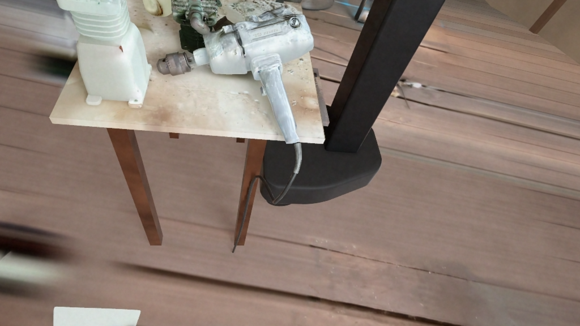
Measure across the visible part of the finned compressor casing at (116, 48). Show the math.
Actual size ≈ 13.0 cm
Edge pixels: (78, 59), (142, 41)
Apparent size = sqrt((142 - 78)^2 + (59 - 41)^2) = 66 px
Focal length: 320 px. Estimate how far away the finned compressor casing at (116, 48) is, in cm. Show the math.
Distance = focal length * actual size / apparent size = 320 * 13.0 / 66 = 63.0 cm
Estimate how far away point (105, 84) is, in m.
0.673
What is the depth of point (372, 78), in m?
1.193
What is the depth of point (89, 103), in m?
0.684
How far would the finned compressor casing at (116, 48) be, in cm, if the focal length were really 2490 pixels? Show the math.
Distance = focal length * actual size / apparent size = 2490 * 13.0 / 66 = 490.5 cm
